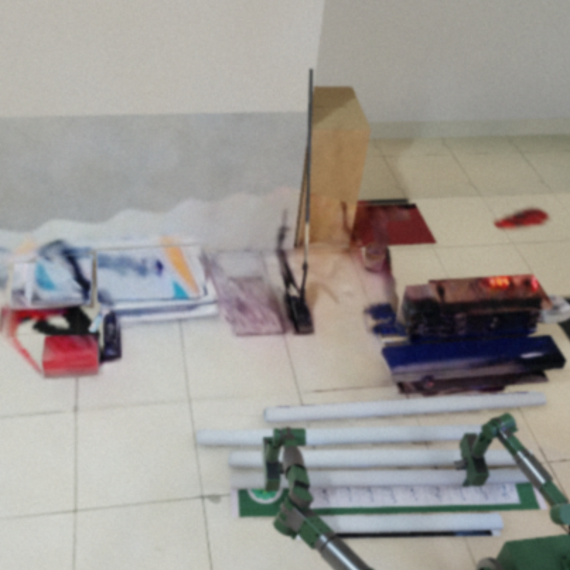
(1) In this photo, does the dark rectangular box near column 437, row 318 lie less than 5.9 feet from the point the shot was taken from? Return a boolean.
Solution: False
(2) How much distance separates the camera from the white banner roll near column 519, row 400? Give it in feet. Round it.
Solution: Around 9 feet
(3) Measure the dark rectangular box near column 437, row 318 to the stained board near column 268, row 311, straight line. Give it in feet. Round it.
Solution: Around 2 feet
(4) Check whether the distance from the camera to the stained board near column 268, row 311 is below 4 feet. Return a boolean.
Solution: False
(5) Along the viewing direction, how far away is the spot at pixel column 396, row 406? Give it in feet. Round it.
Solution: Around 9 feet
